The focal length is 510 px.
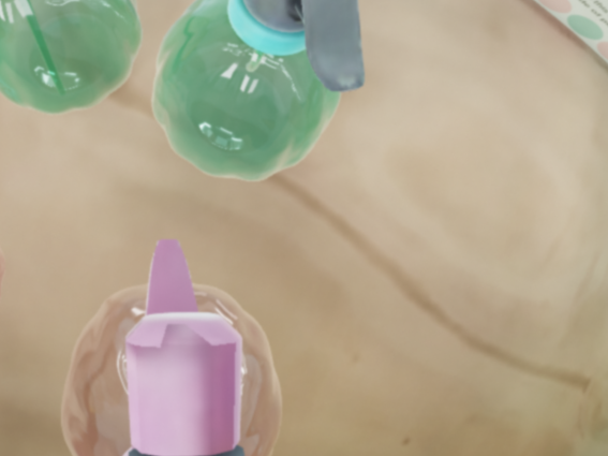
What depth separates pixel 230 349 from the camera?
5.0 centimetres

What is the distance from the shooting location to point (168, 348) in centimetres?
4.7

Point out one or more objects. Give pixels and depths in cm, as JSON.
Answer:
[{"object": "green spray bottle", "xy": [78, 0], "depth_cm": 17.2}]

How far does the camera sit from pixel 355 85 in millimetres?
128

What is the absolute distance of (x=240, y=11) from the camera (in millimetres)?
143
